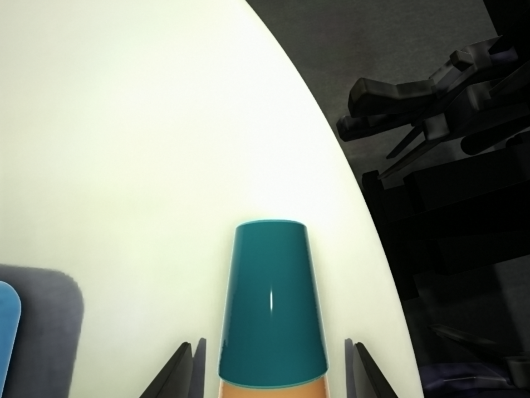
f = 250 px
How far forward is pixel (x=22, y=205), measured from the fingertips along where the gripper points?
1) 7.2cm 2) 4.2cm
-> 2)
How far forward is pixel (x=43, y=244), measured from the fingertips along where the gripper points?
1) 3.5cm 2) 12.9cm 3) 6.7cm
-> 1)
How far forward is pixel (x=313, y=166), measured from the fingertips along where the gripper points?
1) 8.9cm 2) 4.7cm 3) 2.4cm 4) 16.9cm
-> 2)
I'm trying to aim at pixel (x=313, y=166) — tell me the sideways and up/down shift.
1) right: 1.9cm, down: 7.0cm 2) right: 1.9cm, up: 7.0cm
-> 2)
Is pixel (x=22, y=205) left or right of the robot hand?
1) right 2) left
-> 2)
